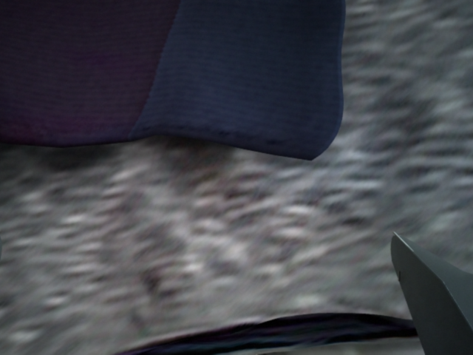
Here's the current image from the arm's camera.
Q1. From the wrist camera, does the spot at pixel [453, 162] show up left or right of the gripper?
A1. right

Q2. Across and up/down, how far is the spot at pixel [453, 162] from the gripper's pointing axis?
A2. 0.115 meters to the right, 0.021 meters down

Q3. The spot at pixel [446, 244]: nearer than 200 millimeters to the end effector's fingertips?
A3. yes

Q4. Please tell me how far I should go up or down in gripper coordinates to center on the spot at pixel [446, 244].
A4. 0.046 meters down

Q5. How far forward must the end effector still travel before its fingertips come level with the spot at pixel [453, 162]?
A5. 0.096 meters

